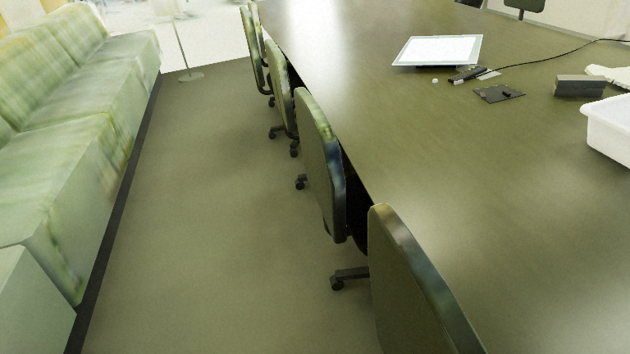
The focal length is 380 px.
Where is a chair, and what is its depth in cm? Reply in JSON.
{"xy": [341, 212], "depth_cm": 102.4}
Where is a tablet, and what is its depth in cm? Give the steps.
Location: (434, 53)
Endpoints: (399, 53), (479, 50)
Apparent size = sqrt((479 - 399)**2 + (53 - 50)**2) = 80 px
True size ~ 31.0 cm
Distance from the camera = focal length * true size / apparent size = 380 * 31.0 / 80 = 147.2 cm
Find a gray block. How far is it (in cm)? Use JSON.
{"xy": [582, 80], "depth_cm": 116.0}
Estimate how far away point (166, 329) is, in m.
1.545
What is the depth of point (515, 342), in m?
0.577
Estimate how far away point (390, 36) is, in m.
2.007
